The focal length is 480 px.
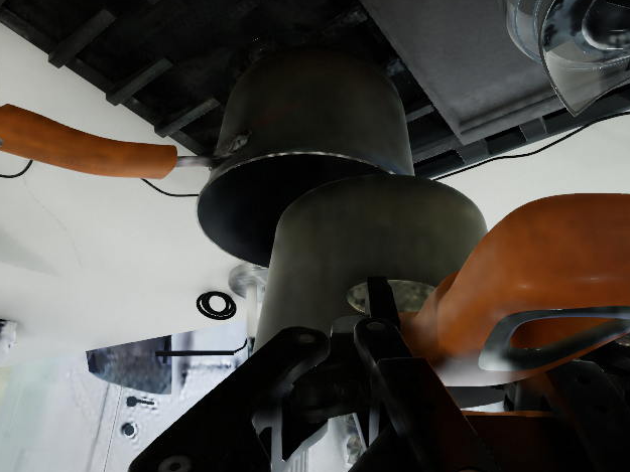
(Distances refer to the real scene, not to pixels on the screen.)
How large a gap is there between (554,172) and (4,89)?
0.63m

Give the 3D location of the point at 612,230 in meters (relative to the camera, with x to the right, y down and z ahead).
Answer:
(0.034, -0.001, 0.054)

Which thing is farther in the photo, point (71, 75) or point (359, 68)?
point (71, 75)

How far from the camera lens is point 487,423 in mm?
93

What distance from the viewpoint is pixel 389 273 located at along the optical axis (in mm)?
244

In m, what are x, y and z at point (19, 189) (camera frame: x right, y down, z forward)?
(-0.403, -0.063, 0.659)

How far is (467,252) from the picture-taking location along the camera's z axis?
264 millimetres

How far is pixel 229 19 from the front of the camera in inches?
17.26

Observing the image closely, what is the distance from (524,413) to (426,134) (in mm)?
449

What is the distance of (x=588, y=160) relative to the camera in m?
0.57

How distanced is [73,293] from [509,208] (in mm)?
856

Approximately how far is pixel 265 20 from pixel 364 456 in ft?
1.40

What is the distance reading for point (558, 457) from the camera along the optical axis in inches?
3.33

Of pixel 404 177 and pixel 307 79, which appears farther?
pixel 307 79

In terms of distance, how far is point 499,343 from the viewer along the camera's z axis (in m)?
0.08

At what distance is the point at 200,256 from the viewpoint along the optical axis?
83.0 centimetres

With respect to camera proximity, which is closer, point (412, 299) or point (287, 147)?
point (412, 299)
